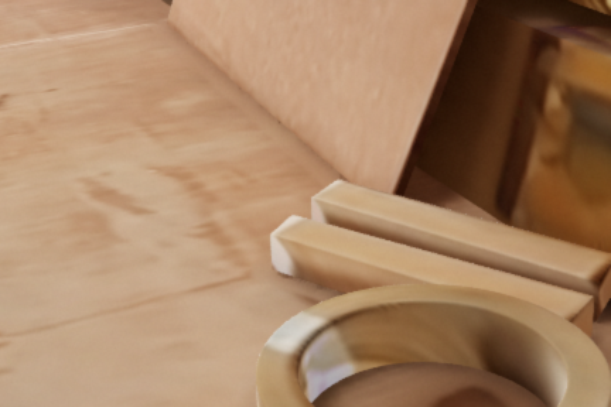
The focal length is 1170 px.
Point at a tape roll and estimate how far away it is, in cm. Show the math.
Position in the image: (408, 315)
Endpoints: (264, 345), (596, 345)
Size in the image = 596 - 264 = 332 px
True size ≈ 10.0 cm
Depth = focal length * true size / size in the image = 1170 * 10.0 / 332 = 35.2 cm
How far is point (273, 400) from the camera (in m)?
0.333
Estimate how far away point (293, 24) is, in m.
0.605
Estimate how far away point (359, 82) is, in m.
0.533
